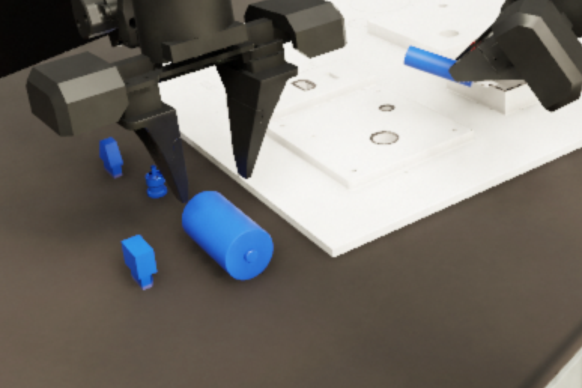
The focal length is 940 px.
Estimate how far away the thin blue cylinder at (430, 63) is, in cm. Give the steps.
Real size ≈ 3.2 cm
Endpoints: (404, 54), (448, 69)
Size in pixels = sqrt((448 - 404)^2 + (69 - 54)^2) = 46 px
Distance = focal length * real size / size in pixels = 940 * 3.2 / 46 = 65.4 cm
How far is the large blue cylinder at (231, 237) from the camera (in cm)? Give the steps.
Real size ≈ 6.5 cm
Endpoints: (191, 199), (263, 269)
Size in pixels = sqrt((263 - 191)^2 + (269 - 199)^2) = 100 px
Distance = focal length * real size / size in pixels = 940 * 6.5 / 100 = 61.1 cm
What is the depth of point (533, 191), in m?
0.62
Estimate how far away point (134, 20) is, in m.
0.56
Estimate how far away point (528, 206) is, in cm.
60.4
